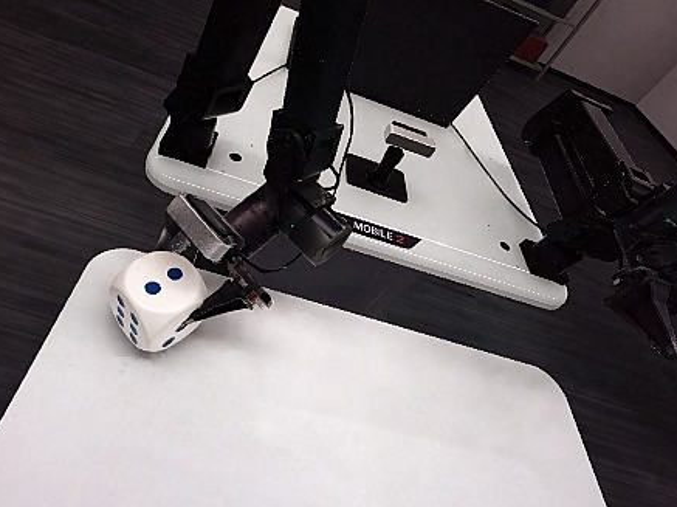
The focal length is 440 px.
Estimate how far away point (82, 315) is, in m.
0.508
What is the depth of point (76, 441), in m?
0.424
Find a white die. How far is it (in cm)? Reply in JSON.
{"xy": [147, 315], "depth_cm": 44.5}
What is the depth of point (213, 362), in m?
0.525
